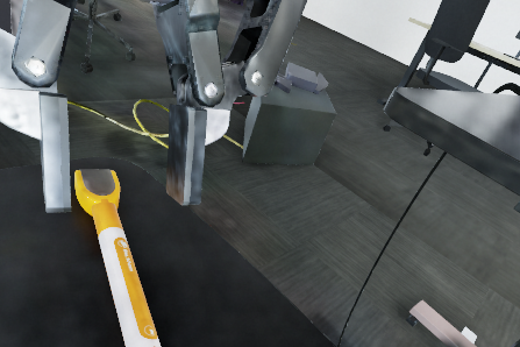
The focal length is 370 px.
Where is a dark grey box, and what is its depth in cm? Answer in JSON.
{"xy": [291, 128], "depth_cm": 174.1}
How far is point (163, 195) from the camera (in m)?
0.197
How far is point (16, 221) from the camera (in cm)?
15.3
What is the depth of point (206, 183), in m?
1.521
